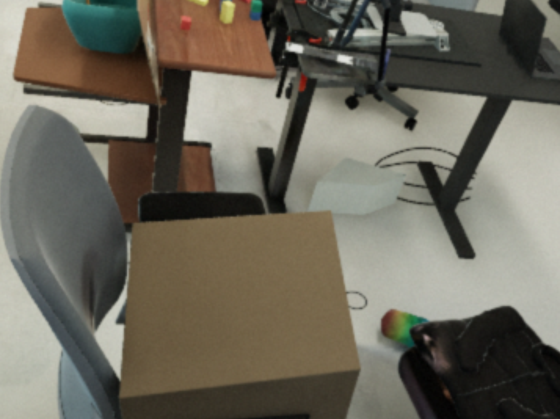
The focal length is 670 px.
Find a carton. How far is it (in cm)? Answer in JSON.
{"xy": [261, 339], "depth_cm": 105.9}
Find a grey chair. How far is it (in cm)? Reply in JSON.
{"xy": [52, 195], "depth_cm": 107.9}
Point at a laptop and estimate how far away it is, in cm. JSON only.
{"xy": [527, 44], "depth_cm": 228.1}
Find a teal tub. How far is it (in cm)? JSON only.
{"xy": [88, 8], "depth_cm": 194.4}
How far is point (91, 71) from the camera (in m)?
2.02
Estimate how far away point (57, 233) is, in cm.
107.9
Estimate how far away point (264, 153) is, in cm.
289.4
